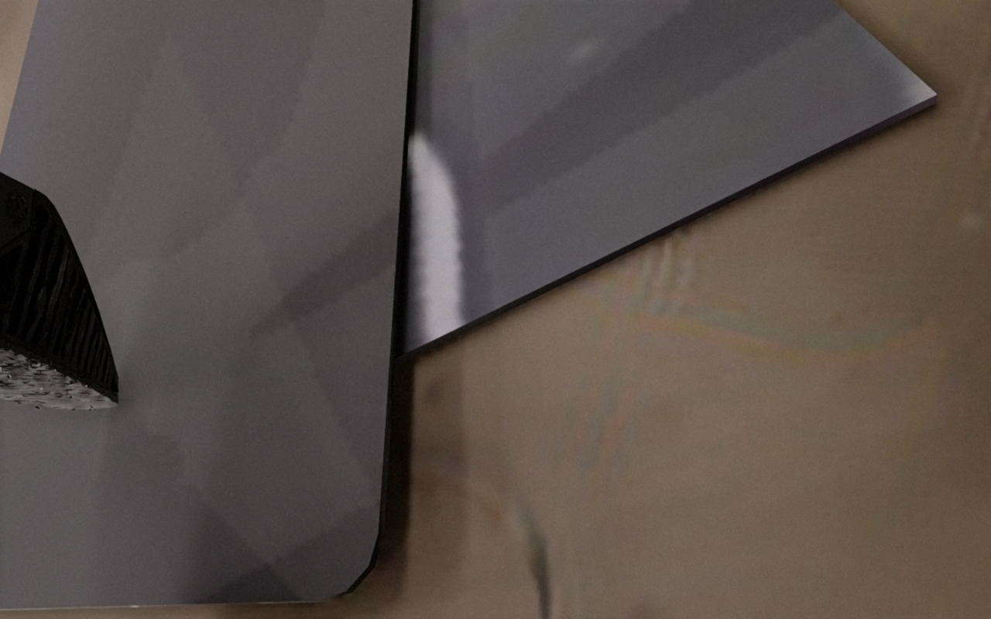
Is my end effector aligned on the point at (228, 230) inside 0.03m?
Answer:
no
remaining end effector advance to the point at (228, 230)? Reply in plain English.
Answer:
The axial distance from the jaws to the point at (228, 230) is 0.007m.
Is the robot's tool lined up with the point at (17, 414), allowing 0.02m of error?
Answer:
no
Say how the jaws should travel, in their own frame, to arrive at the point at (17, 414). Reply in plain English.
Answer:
The fingertips will meet the point at (17, 414) after a gripper-frame move of 0.027m left, 0.026m up and 0.014m forward.
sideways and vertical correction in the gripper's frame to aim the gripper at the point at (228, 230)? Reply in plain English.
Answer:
The in-plane displacement from the gripper axis to the point at (228, 230) amounts to 0.020m right and 0.063m up.
